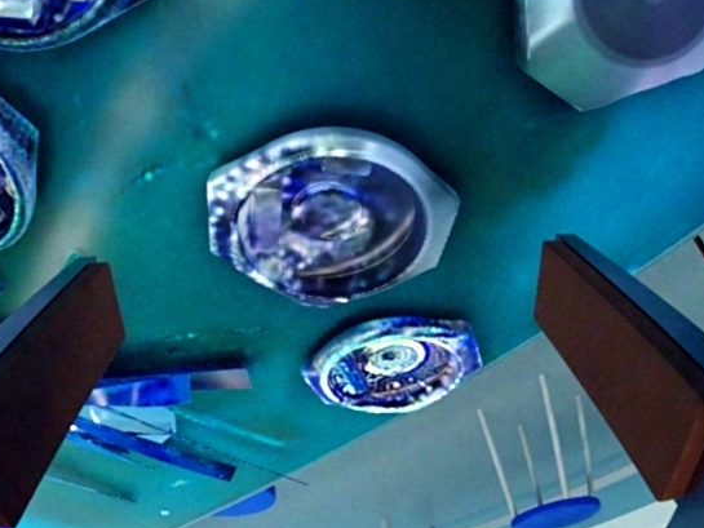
Q1. How far is pixel (91, 369) from me, looking through this camera? Measure in m. Number only.
A1. 0.071

Q2. what depth is pixel (252, 436) at
Measure in m. Number only.
A2. 0.209

Q3. Give me the depth of pixel (212, 461). Measure in m. Number only.
A3. 0.221

Q4. Compute the norm of the vector from the dark blue strip at (218, 467) to pixel (91, 369). Measure in m. Number only.
A4. 0.173

Q5. Depth to the dark blue strip at (218, 467), please. Measure in m. Number only.
A5. 0.224

Q6. Roughly how much farther back than pixel (336, 132) is pixel (459, 280)? Measure in m. Number only.
A6. 0.045

Q7. i need the depth for pixel (128, 346)
Measure in m. Number only.
A7. 0.158

